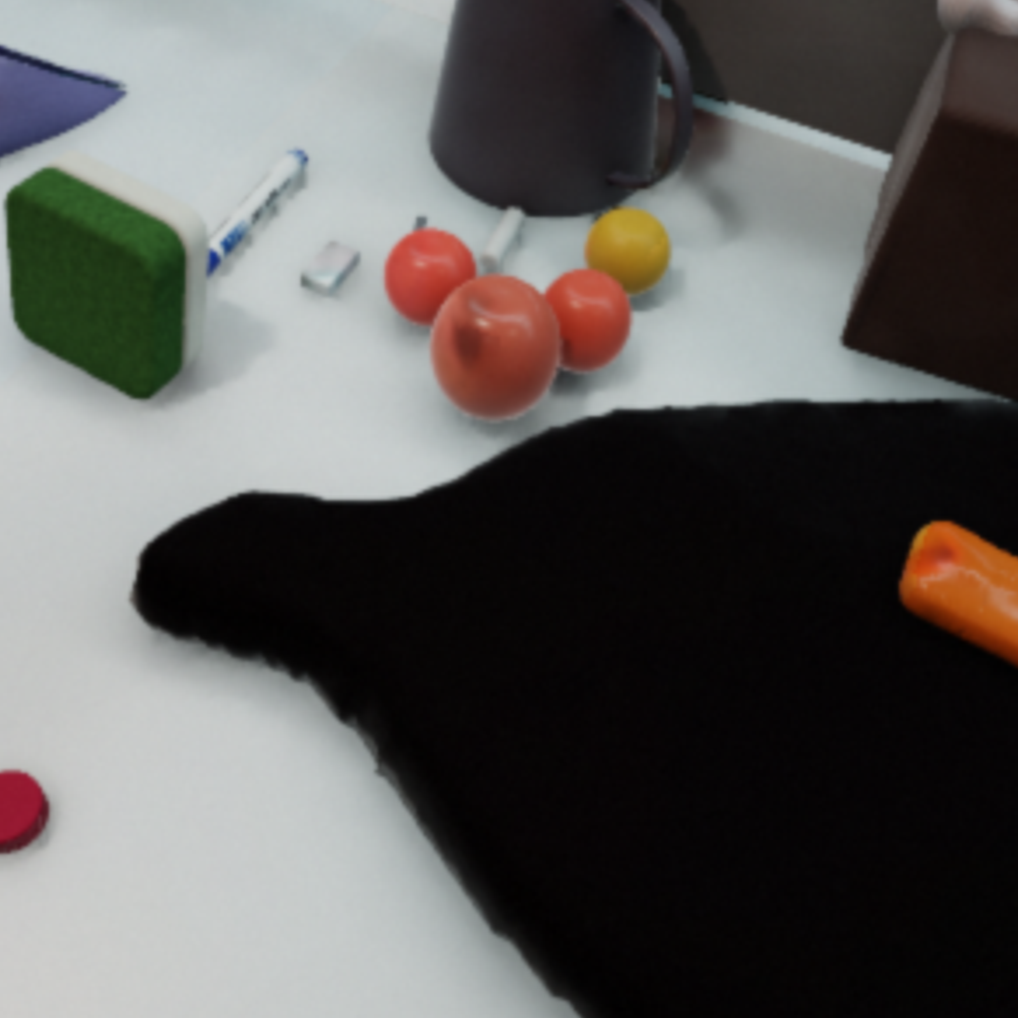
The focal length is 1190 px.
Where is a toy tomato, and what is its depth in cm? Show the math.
Position in the image: (509, 320)
Edges: (495, 272), (495, 418)
Span in the image = 418 - 272 = 146 px
Actual span: about 7.6 cm
Depth = focal length * actual span / span in the image = 1190 * 7.6 / 146 = 61.9 cm
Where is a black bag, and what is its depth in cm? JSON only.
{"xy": [904, 1002], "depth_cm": 41.5}
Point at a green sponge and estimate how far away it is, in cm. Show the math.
Position in the image: (78, 267)
Edges: (7, 224), (205, 324)
Span in the image = sqrt((205 - 7)^2 + (324 - 224)^2) = 222 px
Actual span: about 11.1 cm
Depth = focal length * actual span / span in the image = 1190 * 11.1 / 222 = 59.5 cm
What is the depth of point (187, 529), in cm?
52.5
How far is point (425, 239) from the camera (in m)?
0.668
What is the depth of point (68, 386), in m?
0.642
